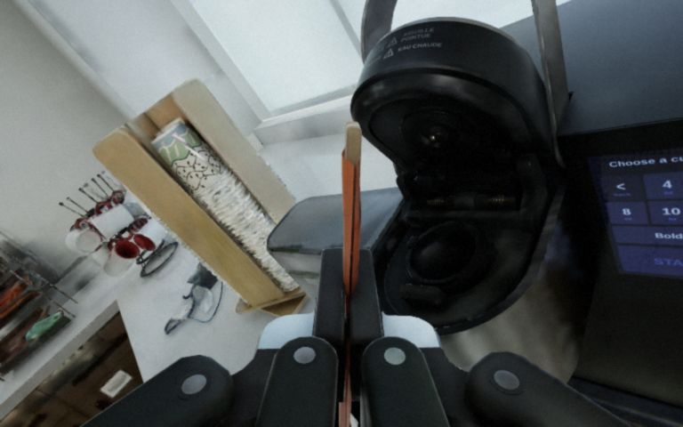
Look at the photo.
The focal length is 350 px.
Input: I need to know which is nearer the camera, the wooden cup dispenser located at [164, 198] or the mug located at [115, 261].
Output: the wooden cup dispenser
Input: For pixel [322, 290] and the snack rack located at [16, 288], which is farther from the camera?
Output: the snack rack located at [16, 288]
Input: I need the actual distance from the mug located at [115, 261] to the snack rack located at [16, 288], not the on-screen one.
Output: about 0.618 m
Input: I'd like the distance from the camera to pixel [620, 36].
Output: about 0.233 m
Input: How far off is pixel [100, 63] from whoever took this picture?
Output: about 1.573 m
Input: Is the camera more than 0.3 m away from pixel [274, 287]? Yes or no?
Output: yes
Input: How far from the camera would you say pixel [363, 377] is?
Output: about 0.064 m
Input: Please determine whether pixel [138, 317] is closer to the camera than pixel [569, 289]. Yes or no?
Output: no
